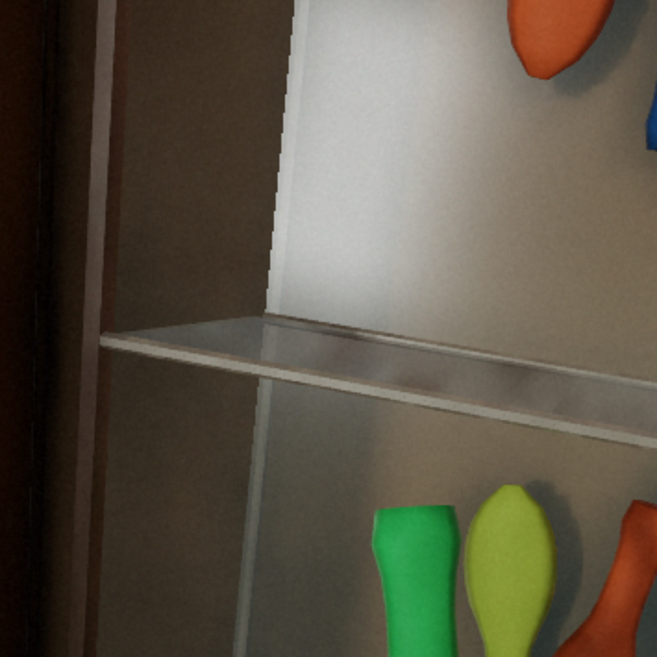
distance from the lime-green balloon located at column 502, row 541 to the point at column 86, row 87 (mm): 106
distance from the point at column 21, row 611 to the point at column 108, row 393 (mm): 89
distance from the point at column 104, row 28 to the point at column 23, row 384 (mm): 86
